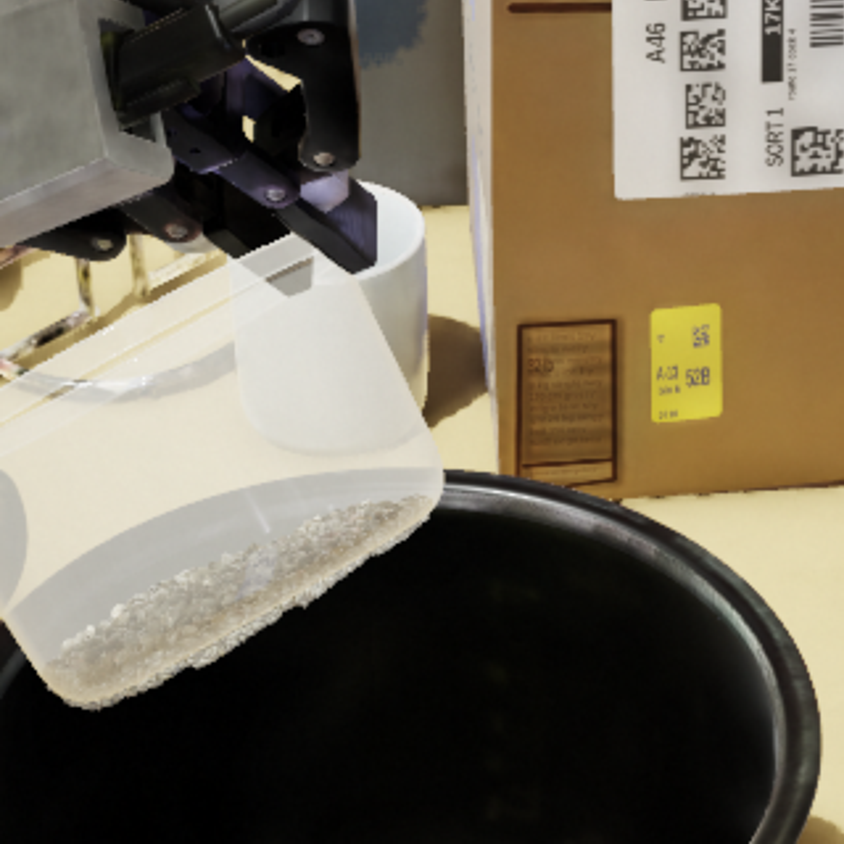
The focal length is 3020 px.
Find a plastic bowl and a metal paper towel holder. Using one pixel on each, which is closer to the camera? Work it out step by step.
Plastic bowl: at (209, 478), depth ≈ 71.8 cm
Metal paper towel holder: at (67, 325), depth ≈ 124.7 cm
Comparison: 71.8 < 124.7
Closer to the camera: plastic bowl
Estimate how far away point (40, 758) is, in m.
0.871
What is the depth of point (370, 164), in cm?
133.7
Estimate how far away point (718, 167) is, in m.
1.090
